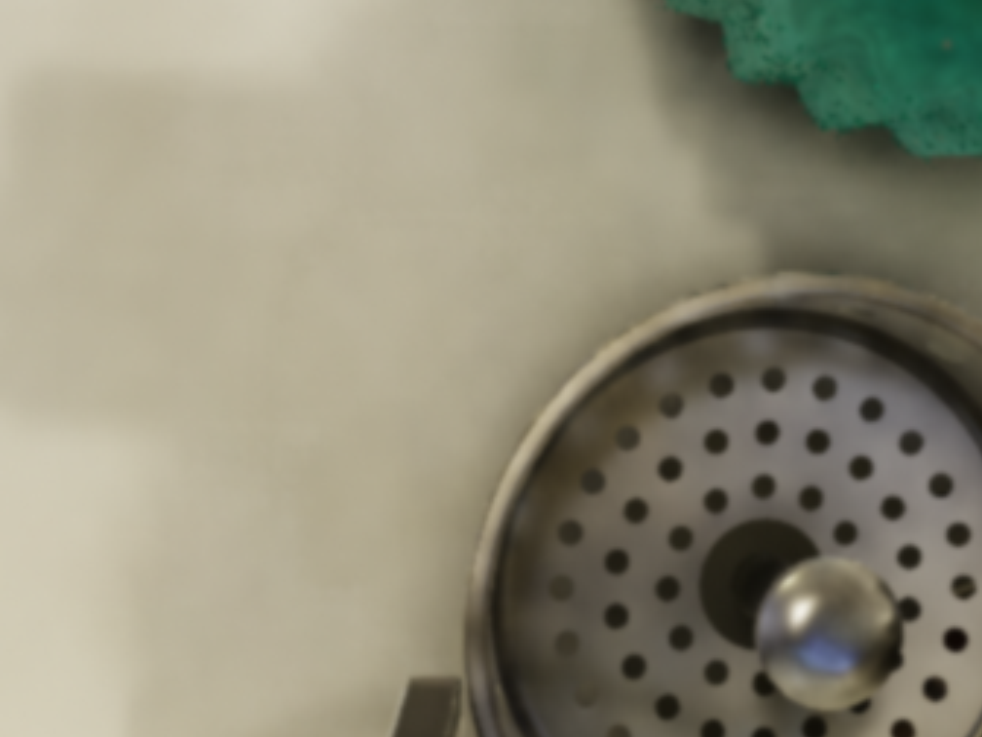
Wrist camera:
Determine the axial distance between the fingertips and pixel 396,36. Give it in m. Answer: 0.017
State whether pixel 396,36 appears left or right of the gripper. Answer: left
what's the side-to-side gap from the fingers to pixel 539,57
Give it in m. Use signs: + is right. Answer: -0.034
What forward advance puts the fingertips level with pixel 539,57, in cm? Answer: 1.7
